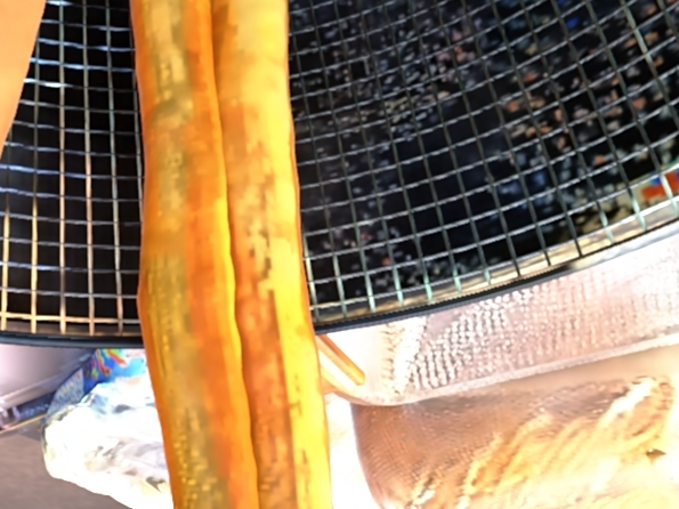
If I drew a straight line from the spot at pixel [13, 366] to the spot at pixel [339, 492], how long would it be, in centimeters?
35.4 cm
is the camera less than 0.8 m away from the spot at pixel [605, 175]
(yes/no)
yes
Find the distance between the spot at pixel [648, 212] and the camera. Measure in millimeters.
313 mm
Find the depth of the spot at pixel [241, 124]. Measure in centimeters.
30.5 cm
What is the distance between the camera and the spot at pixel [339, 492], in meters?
0.822 m
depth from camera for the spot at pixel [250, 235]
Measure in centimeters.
29.4 cm
